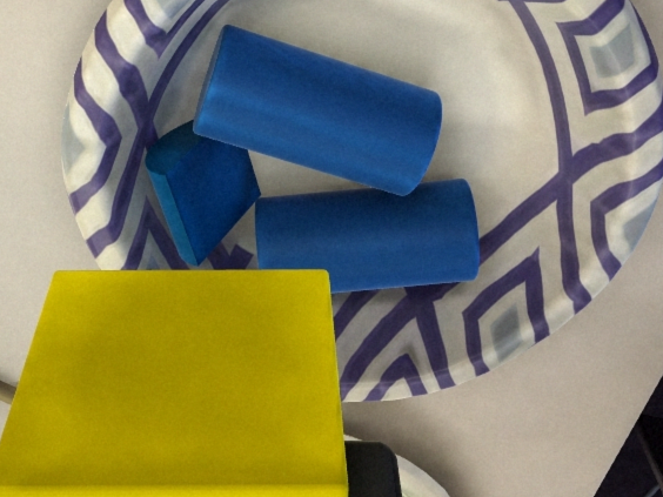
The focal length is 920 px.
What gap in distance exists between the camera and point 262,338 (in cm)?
9.0

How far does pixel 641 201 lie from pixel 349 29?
8.6cm

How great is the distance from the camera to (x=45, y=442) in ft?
0.26

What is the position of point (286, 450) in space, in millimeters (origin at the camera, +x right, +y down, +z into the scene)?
(-4, 17, 78)

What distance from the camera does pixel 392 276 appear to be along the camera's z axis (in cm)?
25.5

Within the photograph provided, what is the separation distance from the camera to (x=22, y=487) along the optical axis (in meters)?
0.07

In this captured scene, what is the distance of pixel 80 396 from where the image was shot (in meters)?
0.08

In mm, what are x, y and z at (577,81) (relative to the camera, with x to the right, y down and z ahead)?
(61, -42, 233)

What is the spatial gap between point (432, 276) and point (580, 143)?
0.172 ft

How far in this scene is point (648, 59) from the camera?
0.21m

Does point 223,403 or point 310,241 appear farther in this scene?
point 310,241

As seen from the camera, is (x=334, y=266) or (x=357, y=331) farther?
(x=357, y=331)

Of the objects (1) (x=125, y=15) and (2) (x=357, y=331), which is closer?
(1) (x=125, y=15)

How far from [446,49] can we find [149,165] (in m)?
0.09

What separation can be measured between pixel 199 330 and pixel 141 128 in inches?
6.18

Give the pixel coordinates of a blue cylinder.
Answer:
[341, 108]

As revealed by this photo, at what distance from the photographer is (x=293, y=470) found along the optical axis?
7.7 centimetres

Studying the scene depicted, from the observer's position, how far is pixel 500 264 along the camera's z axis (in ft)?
0.89
